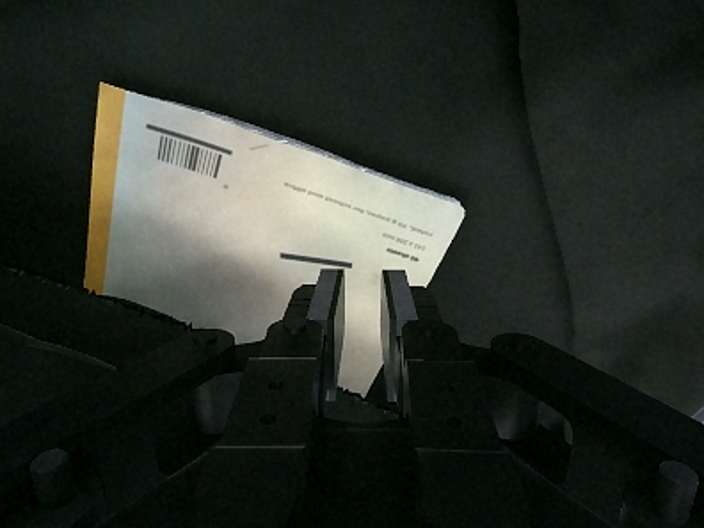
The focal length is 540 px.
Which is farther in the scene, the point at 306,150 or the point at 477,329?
the point at 477,329

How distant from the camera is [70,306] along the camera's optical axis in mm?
188

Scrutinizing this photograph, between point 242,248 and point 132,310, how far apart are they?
0.164 ft

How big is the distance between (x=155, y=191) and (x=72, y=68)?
2.05 inches

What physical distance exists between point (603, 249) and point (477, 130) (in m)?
0.072

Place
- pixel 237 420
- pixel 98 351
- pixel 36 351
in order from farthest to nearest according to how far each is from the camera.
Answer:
pixel 98 351 → pixel 36 351 → pixel 237 420

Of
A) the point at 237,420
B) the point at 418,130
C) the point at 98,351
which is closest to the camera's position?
the point at 237,420

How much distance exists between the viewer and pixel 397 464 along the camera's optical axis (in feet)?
0.262

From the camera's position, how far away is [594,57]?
6.95 inches

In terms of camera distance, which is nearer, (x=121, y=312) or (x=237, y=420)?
(x=237, y=420)

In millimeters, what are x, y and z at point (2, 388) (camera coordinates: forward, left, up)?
(143, 92, -33)

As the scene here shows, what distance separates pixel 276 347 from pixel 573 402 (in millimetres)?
57

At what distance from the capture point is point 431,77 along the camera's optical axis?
194 mm

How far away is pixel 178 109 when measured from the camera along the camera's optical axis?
0.197 m

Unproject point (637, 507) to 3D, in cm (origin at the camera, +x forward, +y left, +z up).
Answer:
(8.1, -4.2, -3.6)

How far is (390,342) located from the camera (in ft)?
0.417

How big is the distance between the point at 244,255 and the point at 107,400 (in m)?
0.139

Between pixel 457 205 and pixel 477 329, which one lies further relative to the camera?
pixel 477 329

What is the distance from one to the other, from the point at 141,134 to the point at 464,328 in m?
0.163

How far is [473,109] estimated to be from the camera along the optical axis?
7.85 inches

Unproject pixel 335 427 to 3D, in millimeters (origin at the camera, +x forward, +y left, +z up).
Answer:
(90, 3, -27)

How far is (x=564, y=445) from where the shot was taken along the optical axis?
0.112 meters

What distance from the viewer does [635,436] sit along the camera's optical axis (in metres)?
0.085
